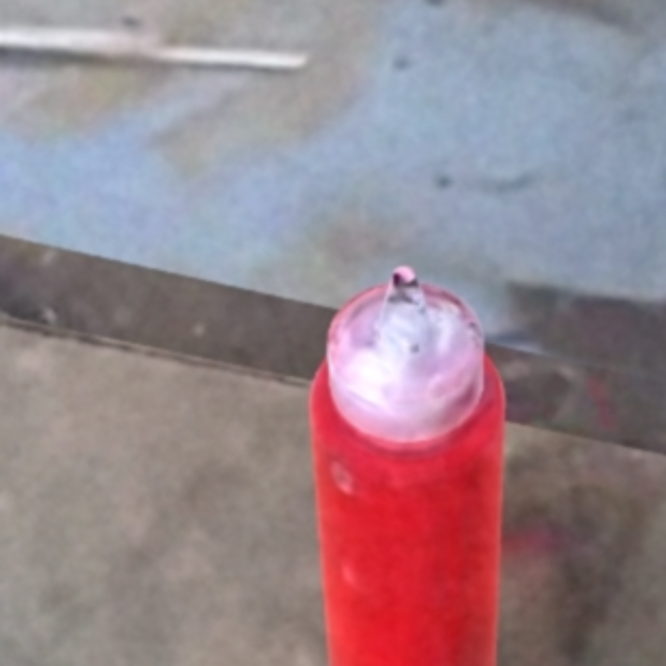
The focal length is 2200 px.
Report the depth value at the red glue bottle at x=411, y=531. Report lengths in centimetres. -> 64.4 cm
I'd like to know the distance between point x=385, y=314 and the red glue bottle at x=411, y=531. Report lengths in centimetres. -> 7.4 cm
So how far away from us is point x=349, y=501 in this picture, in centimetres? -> 64.3 cm
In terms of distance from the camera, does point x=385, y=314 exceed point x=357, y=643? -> no
